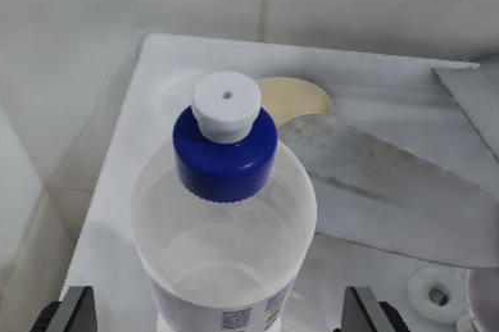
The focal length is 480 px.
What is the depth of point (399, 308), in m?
0.368
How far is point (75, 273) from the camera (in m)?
0.294
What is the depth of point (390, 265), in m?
0.387
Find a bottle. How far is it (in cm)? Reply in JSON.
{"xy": [199, 260], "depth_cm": 12.8}
